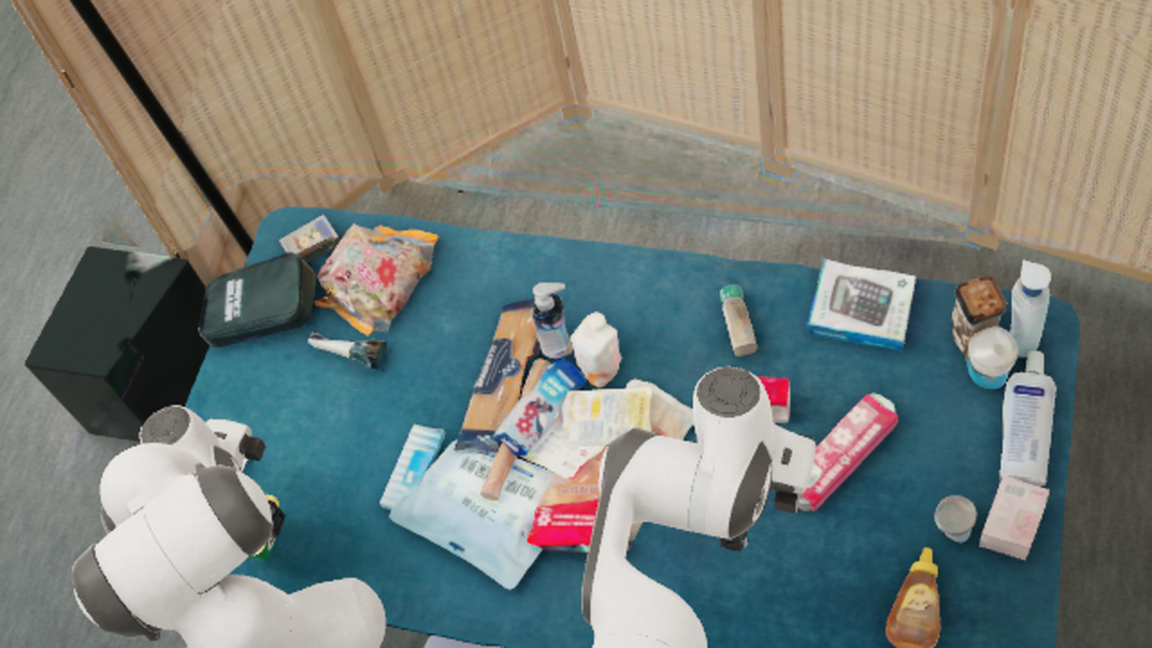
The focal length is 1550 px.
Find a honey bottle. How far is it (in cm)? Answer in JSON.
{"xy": [918, 616], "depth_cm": 212.9}
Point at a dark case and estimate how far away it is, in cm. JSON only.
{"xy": [245, 292], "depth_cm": 253.8}
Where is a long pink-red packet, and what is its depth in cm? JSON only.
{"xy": [866, 425], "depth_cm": 229.6}
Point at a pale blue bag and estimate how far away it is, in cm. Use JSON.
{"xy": [458, 524], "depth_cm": 232.4}
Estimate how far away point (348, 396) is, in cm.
248.7
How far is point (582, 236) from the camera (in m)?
3.488
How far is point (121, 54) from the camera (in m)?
2.775
